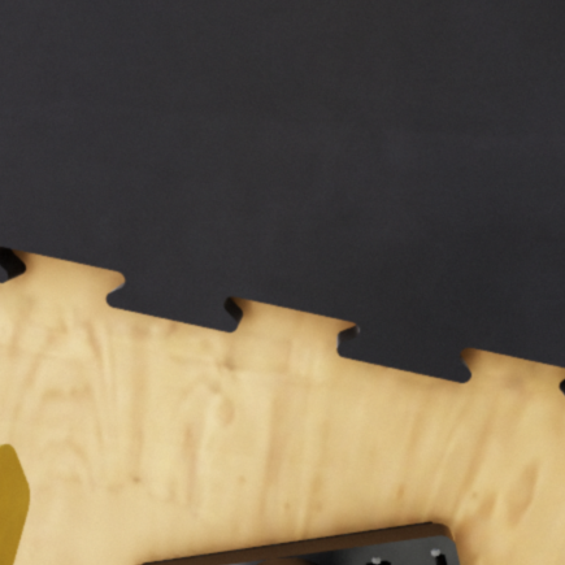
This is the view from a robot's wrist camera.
Q1. Give the depth of the point at <463, 399> relative to the camera. [m] Round it. Digits only.
A1. 0.29

Q2. Can you tell if the point at <163, 346> is more than 0.16 metres away from the camera? Answer yes or no.
A2. Yes.

Q3. If I drew a straight line from the point at <487, 301> to the point at <9, 551>, how long would it be, in m? Round it. Digits only.
A3. 0.22

Q4. So how far away from us is the point at <104, 344> in this picture, in m? Round it. Digits only.
A4. 0.31

Q5. What's the distance between the point at <463, 399> and the point at <104, 344>, in m? Round it. Digits only.
A5. 0.20

Q6. The point at <337, 279> to the point at <163, 346>, how far, in m? Round it. Digits only.
A6. 0.10

Q7. please estimate depth for the point at <487, 301>
[m] Round it. Digits only.
A7. 0.26

